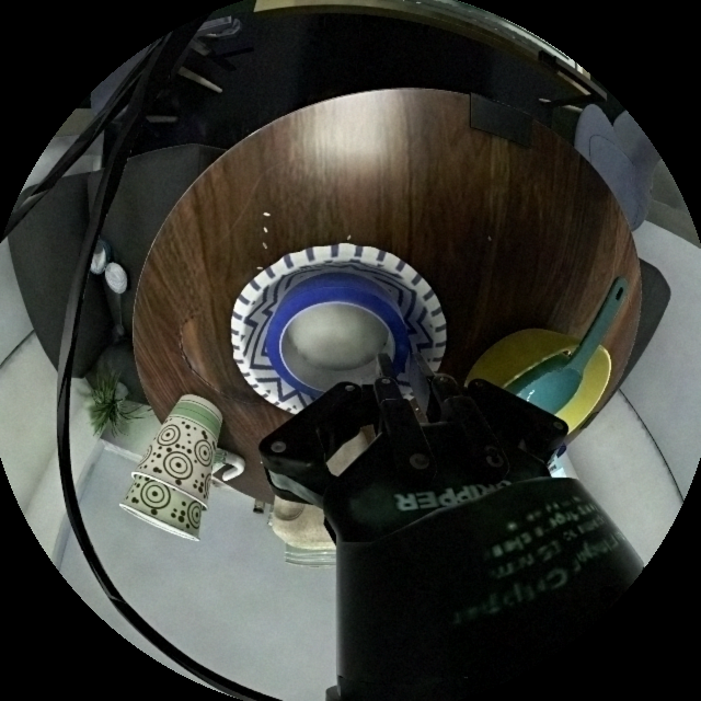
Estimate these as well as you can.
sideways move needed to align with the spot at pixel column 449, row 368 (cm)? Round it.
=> Right: 6 centimetres.
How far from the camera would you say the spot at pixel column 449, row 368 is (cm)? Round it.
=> 22 centimetres.
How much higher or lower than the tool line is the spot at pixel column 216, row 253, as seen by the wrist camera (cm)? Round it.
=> Up: 8 centimetres.
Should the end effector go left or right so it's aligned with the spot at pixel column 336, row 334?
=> Left.
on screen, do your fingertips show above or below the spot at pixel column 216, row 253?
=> Below.
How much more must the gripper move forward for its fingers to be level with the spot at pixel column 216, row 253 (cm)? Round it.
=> 2 centimetres.
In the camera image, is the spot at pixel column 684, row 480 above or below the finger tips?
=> Below.
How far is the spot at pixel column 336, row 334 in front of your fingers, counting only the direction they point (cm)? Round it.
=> 4 centimetres.
